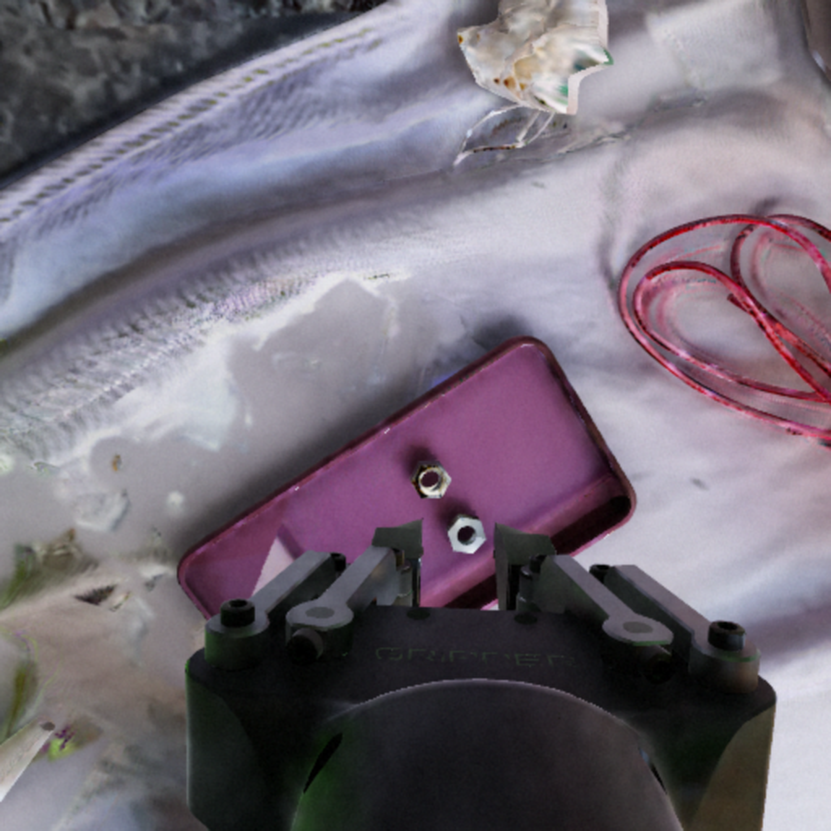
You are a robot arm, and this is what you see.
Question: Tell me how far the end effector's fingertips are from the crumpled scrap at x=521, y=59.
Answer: 151 mm

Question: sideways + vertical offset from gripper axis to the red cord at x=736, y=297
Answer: 100 mm to the right, 72 mm up

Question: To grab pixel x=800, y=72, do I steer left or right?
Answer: right

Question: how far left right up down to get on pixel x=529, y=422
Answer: 28 mm to the right, 25 mm up

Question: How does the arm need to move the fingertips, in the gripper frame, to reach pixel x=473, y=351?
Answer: 7 mm to the right, 52 mm up, 49 mm forward

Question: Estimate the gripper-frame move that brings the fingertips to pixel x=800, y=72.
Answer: 126 mm to the right, 153 mm up, 65 mm forward

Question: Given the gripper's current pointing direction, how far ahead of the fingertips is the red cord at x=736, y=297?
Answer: 46 mm

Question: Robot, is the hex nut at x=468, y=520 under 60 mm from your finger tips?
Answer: yes

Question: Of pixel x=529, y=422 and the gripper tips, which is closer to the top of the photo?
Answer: pixel x=529, y=422

